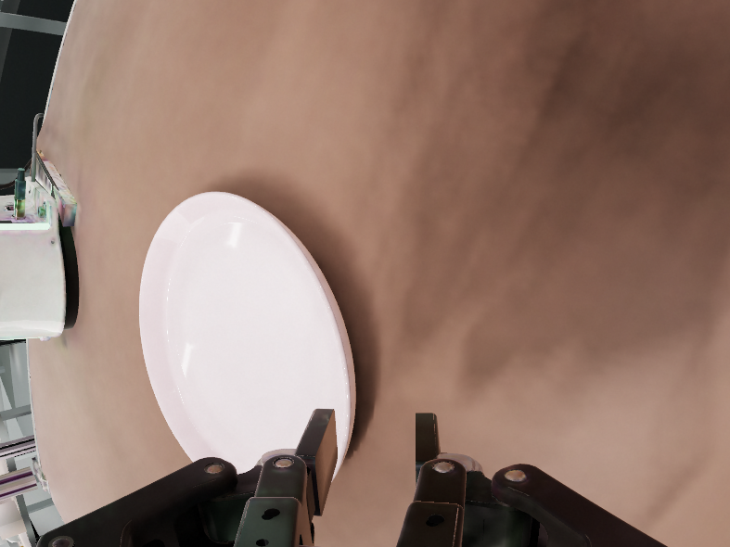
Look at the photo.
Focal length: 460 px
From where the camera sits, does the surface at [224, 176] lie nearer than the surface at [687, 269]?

Nope

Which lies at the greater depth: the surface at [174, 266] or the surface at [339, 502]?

The surface at [174, 266]

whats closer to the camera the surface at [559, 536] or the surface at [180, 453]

The surface at [559, 536]

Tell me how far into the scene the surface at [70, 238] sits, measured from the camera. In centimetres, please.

Roughly 42.9 centimetres

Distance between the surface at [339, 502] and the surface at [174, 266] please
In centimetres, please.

Roughly 18.1 centimetres

